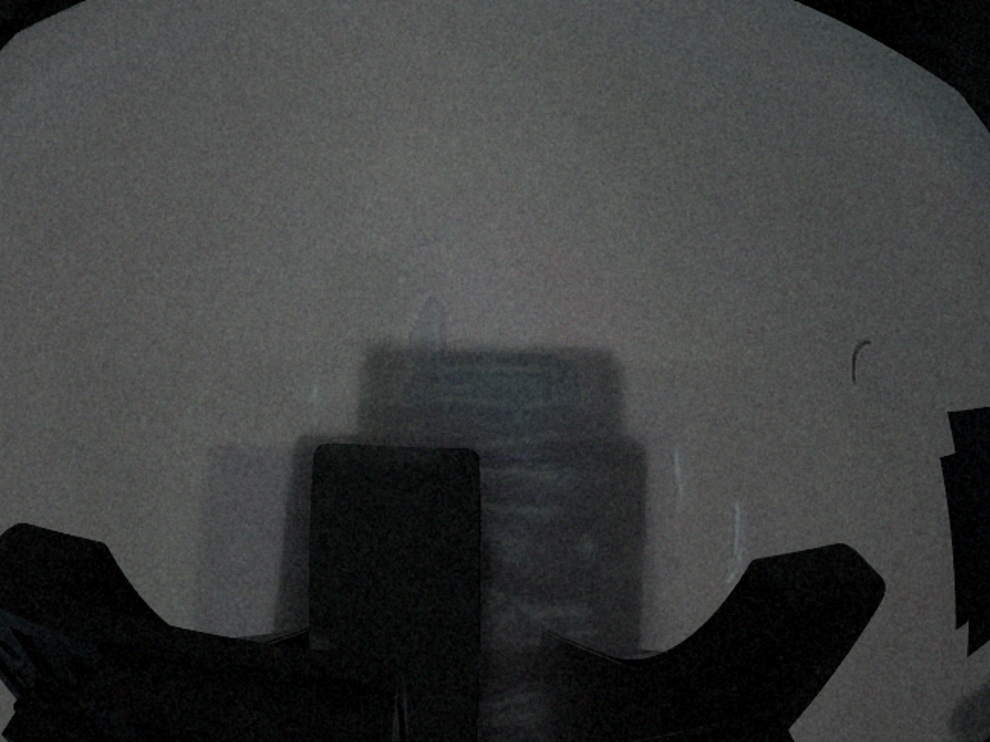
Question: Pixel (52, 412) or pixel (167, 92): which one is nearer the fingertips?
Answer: pixel (52, 412)

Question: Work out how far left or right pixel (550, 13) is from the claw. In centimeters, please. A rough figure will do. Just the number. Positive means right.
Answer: 8

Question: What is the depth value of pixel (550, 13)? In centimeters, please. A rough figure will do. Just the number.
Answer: 29

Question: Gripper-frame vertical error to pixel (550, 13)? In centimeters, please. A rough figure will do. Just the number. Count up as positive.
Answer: 30

